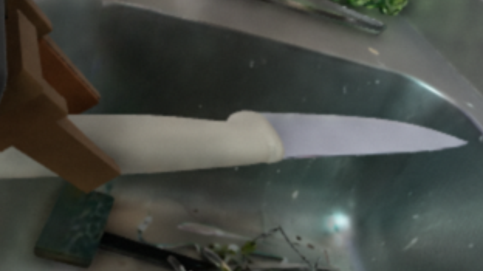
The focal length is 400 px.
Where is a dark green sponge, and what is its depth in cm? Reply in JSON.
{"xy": [87, 214], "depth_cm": 52.6}
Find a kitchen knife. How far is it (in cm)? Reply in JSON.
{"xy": [189, 138], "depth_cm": 16.3}
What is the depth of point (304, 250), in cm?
62.8
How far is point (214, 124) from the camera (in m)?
0.178
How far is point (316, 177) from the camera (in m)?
0.644
